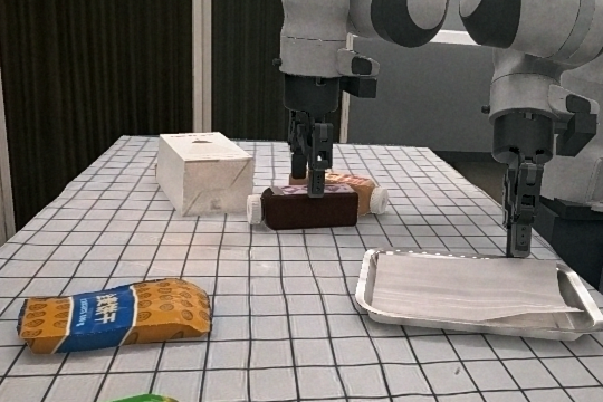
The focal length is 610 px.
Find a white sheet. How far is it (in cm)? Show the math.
Pixel: (533, 290)
Edge pixels: (375, 285), (559, 291)
Apparent size = sqrt((559 - 375)^2 + (291 - 285)^2) = 184 px
True size ≈ 21.3 cm
Distance from the camera = focal length * true size / apparent size = 610 * 21.3 / 184 = 70.6 cm
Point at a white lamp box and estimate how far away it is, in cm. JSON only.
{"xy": [191, 190], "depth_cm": 86.8}
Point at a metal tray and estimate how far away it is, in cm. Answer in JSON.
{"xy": [553, 322], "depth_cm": 64.1}
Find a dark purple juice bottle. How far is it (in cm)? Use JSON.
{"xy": [280, 201], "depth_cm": 83.5}
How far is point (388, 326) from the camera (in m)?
0.608
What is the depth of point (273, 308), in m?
0.625
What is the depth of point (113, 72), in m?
1.397
